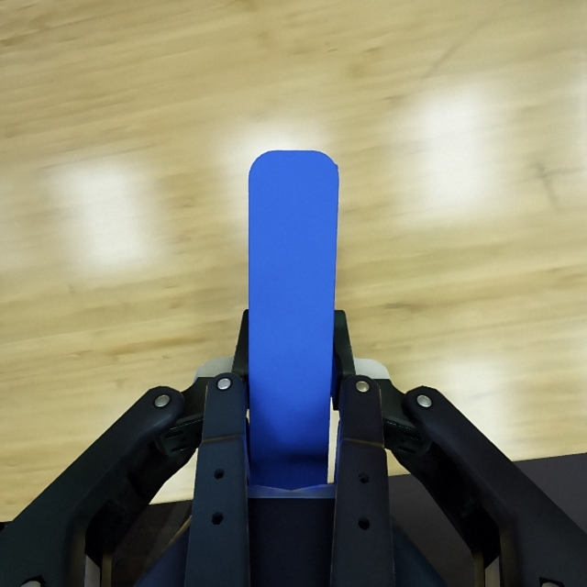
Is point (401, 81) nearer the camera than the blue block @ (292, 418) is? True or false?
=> false
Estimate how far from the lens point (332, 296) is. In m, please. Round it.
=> around 0.10 metres
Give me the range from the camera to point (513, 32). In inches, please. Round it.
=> around 8 inches
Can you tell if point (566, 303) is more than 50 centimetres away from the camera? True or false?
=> false
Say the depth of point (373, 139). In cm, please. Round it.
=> around 21 centimetres
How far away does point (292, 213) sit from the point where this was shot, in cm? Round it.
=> around 9 centimetres
